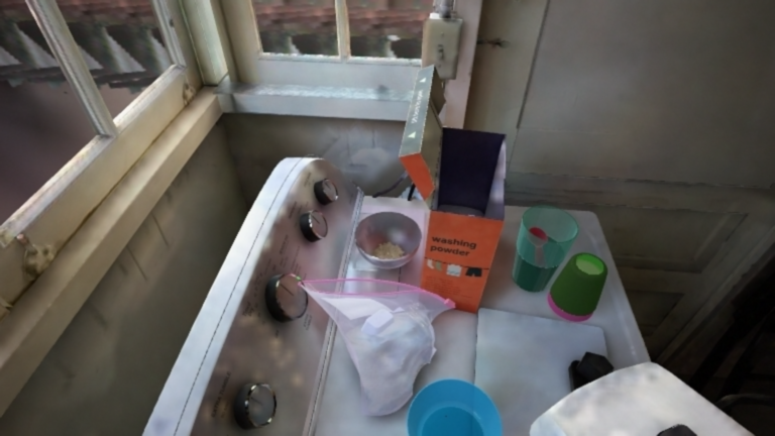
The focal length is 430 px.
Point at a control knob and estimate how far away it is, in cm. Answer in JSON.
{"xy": [283, 304], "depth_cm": 57.8}
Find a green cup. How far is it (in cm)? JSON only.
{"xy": [580, 276], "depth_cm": 66.2}
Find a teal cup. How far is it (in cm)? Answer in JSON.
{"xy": [531, 266], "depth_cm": 71.2}
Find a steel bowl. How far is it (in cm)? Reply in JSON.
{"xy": [366, 229], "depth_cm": 81.1}
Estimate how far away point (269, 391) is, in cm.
51.4
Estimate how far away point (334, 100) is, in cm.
90.2
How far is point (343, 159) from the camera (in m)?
1.050
